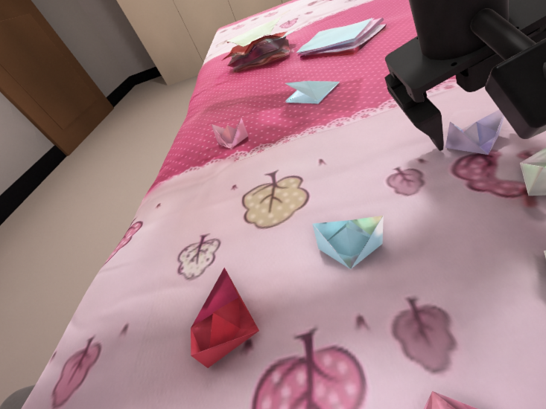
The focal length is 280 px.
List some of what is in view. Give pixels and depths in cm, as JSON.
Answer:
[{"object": "red paper boat", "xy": [226, 310], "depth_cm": 20.5}, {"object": "light blue paper boat", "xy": [360, 240], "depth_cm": 21.5}, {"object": "lavender paper boat", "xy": [476, 134], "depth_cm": 25.6}, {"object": "light blue paper sheet", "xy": [325, 36], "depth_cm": 66.7}, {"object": "light blue folded paper", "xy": [315, 89], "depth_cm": 49.2}]

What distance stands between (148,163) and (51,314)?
91.4 centimetres

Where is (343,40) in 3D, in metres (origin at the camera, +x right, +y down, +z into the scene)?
(0.153, -0.349, 0.589)

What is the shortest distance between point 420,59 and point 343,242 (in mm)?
155

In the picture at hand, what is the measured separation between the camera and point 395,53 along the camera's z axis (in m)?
0.232

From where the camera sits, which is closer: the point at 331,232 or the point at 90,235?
the point at 331,232

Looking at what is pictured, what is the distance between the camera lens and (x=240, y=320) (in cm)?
20.7

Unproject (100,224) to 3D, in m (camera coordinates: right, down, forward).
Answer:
(-0.799, 0.095, 1.414)

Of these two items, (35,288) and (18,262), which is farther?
(18,262)

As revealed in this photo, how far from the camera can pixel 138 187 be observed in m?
1.562

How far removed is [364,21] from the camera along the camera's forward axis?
2.105 feet

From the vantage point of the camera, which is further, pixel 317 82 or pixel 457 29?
pixel 317 82

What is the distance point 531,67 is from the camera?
0.134 m

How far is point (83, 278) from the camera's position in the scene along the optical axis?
1158 millimetres

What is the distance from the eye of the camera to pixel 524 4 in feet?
0.585

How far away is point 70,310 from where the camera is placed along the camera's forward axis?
1.052m

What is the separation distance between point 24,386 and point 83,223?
2.487 feet

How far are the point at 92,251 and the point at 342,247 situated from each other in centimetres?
133.4
